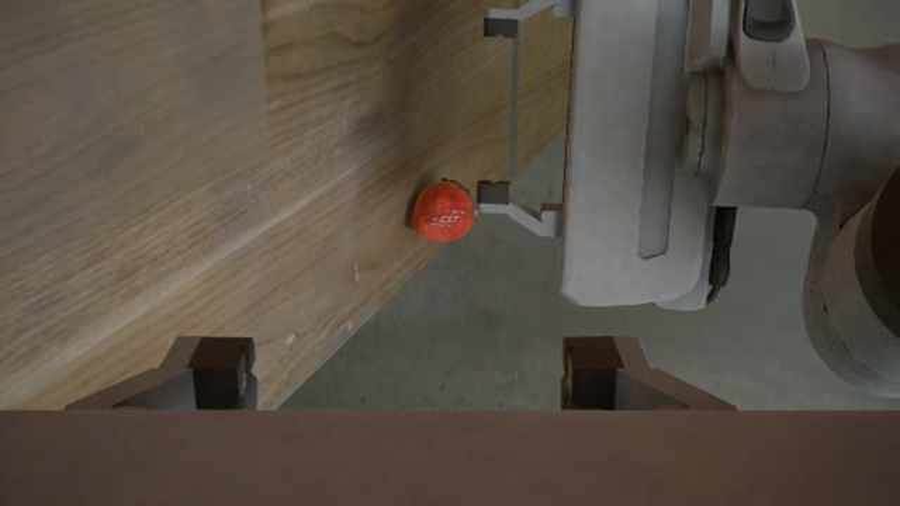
- In the left-right direction, how far is pixel (603, 78) from the fingers?
Options: 9 cm to the right | 9 cm to the left
- 9 cm to the right
- find the forward offset of pixel (546, 219) from the fingertips along the tool axis
Options: 34 cm | 74 cm | 23 cm | 50 cm
- 34 cm
- Report the distance pixel (603, 78) lies ahead of the fingertips along the gripper's heading.
Options: 9 cm | 18 cm | 34 cm
- 34 cm
- pixel (859, 314) less than 20 cm from the end effector fingertips
Options: Yes | No
- No
- Where does pixel (546, 219) sit, left or right, with respect to the gripper?
Options: left | right
- right
